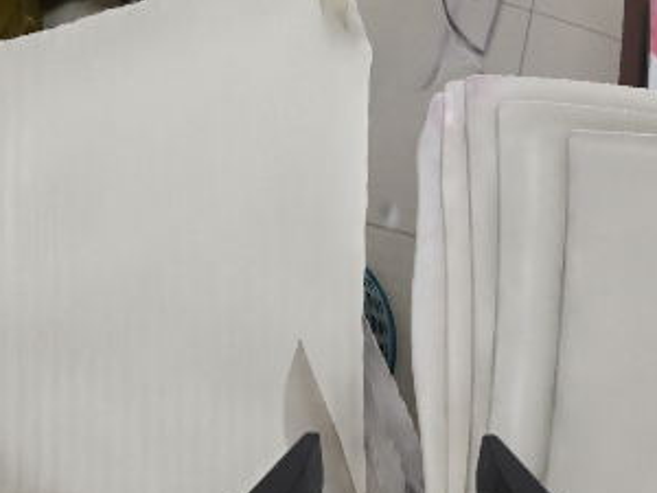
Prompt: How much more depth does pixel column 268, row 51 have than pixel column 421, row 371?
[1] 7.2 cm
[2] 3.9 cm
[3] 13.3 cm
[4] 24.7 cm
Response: 3

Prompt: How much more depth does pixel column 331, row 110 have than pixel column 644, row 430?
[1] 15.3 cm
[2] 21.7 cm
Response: 1

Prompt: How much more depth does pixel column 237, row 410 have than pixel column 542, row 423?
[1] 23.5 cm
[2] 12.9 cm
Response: 2

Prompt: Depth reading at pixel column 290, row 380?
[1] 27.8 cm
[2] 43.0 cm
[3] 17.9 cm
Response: 1

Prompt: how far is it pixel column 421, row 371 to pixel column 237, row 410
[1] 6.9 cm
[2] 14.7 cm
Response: 2

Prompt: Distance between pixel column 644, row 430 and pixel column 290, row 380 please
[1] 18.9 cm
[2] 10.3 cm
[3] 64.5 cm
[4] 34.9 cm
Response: 1

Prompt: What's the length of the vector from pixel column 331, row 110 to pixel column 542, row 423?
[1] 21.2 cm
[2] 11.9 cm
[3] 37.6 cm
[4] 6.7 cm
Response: 1

